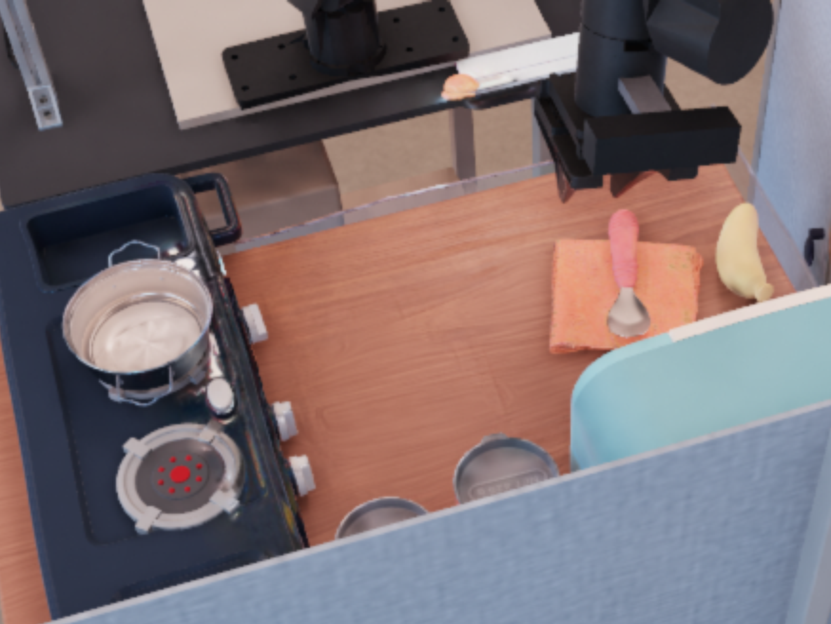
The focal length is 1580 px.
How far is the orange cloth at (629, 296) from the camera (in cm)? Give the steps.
Physical size ≈ 10.5 cm
Edge pixels: (553, 296), (697, 296)
Size in pixels = 697 − 553 = 144 px
Depth = focal length × physical size ÷ size in pixels = 1580 × 10.5 ÷ 144 = 115.2 cm
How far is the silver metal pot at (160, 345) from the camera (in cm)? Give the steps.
Physical size ≈ 9.9 cm
Edge pixels: (93, 372), (190, 270)
Size in pixels = √((190 − 93)² + (372 − 270)²) = 141 px
Depth = focal length × physical size ÷ size in pixels = 1580 × 9.9 ÷ 141 = 110.9 cm
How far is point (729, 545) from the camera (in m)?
0.94
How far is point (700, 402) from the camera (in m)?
0.92
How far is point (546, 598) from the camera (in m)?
0.92
